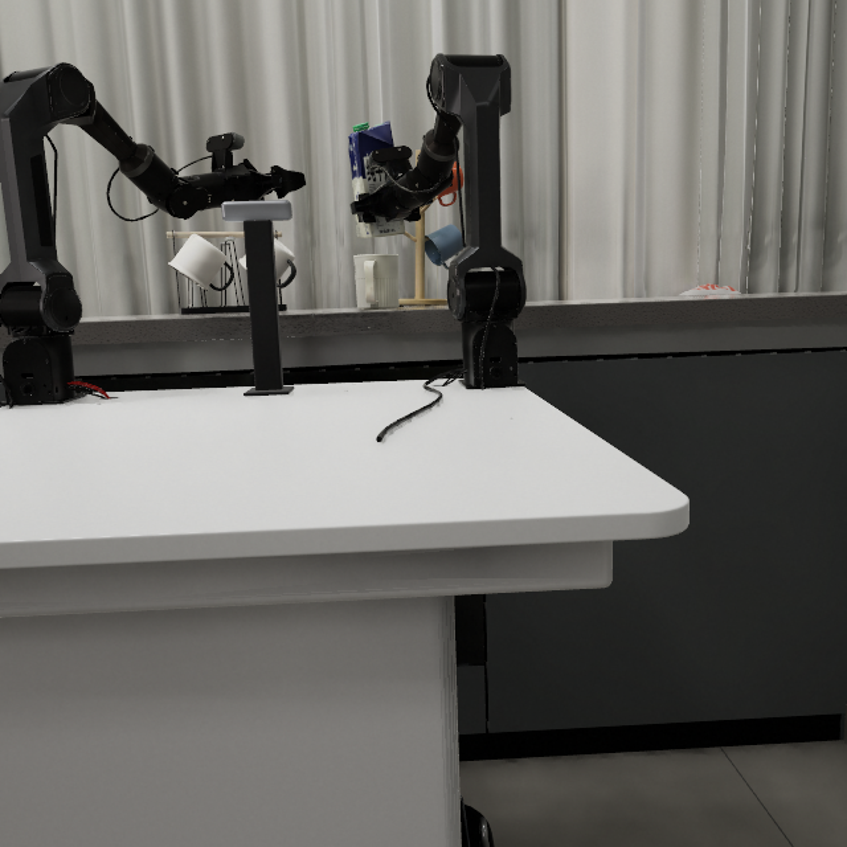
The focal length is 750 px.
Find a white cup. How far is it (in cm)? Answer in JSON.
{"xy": [193, 265], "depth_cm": 156.4}
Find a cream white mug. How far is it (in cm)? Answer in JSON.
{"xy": [379, 287], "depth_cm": 134.8}
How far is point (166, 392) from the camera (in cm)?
107.6
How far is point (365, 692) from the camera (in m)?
0.507
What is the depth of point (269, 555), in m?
0.411
